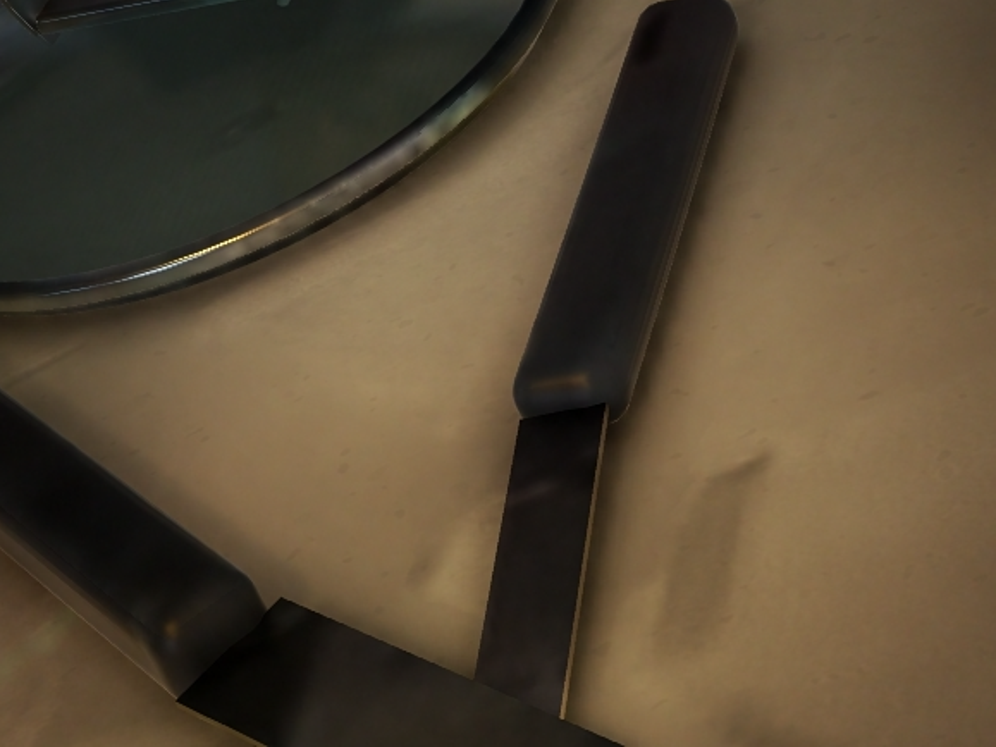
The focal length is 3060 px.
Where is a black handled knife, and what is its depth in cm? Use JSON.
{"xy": [547, 498], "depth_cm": 51.3}
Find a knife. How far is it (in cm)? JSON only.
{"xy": [162, 582], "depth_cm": 50.9}
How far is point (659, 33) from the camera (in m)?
0.608
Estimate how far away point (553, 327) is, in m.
0.539
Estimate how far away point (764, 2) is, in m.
0.632
